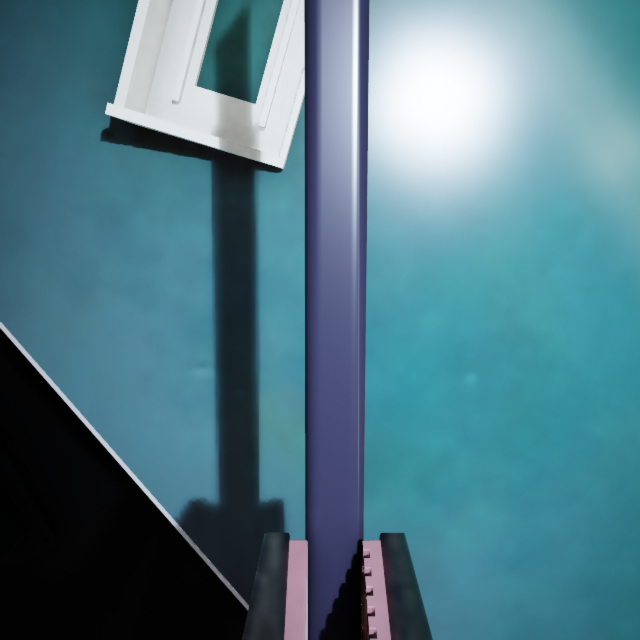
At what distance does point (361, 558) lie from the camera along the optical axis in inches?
5.02

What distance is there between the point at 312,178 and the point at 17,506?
0.673 meters

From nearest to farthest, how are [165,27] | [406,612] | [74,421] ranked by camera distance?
[406,612] < [165,27] < [74,421]

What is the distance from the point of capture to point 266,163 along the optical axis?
21.5 cm

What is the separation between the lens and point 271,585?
114mm

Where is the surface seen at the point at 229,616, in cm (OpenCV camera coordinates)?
(-8.8, 28.9, 72.8)

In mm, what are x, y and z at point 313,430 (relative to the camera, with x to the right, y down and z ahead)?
(-1, 18, 123)

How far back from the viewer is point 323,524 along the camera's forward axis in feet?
0.412

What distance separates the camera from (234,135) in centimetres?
22.0

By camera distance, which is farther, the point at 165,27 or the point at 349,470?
the point at 165,27

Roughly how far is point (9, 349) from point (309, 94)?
0.638 m

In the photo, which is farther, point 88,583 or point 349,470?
point 88,583

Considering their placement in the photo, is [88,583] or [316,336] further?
[88,583]

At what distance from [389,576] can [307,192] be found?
0.061m

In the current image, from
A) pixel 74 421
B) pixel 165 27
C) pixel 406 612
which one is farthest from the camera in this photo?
pixel 74 421

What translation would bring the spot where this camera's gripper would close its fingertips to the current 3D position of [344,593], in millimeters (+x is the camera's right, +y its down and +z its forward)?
(2, 1, 0)

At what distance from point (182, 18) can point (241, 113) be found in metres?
0.031

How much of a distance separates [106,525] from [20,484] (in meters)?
0.088

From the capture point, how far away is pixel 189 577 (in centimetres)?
72.1

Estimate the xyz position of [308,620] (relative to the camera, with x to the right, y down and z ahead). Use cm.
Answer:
(-0.2, 5.2, 12.9)

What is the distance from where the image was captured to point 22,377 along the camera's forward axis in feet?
2.257

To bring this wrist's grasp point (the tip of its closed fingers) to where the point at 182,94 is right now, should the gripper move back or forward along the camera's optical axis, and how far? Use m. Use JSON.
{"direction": "forward", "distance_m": 0.090}

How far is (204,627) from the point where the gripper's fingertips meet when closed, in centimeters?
66.4

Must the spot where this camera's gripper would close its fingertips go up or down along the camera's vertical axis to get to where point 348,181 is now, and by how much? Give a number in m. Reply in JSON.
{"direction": "up", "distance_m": 0.068}

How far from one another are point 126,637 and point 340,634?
0.684 meters

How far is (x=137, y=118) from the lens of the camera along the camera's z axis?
0.640ft

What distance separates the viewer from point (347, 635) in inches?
5.07
